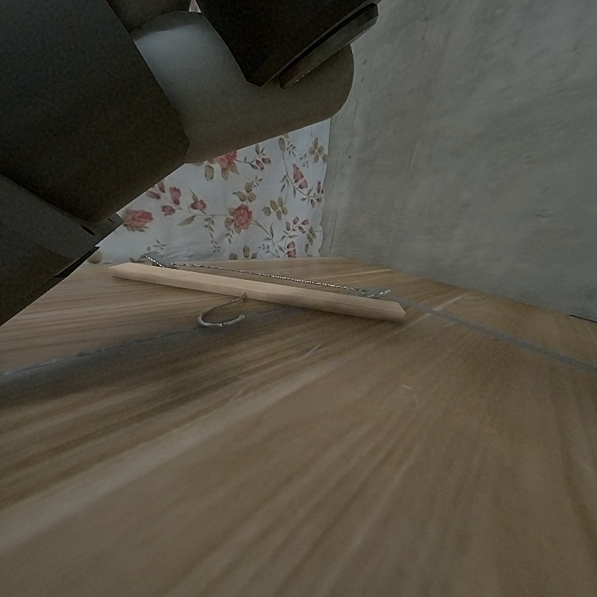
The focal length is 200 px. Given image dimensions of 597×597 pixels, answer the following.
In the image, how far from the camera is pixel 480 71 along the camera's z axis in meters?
0.350

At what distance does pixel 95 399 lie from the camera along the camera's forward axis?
0.097 meters

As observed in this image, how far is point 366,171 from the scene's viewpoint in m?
0.539

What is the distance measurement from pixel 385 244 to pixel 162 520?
57.8cm

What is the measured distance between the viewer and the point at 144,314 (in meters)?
0.176

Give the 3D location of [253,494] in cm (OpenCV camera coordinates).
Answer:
(-1.6, 7.0, 7.0)

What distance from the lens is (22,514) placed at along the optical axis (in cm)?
6.0

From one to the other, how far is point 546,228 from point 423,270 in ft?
0.607

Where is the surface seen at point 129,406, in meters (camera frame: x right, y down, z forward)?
(-0.083, 0.053, 0.096)

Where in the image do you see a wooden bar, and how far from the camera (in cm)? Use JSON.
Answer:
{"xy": [269, 293], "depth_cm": 22.3}

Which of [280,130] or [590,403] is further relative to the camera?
[590,403]

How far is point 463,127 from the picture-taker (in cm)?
37.6

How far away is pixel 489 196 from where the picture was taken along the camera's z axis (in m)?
0.360

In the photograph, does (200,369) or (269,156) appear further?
(269,156)

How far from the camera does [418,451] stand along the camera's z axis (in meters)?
0.090

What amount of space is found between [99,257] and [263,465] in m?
0.390

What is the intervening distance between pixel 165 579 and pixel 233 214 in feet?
1.493

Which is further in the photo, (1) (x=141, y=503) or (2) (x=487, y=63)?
(2) (x=487, y=63)
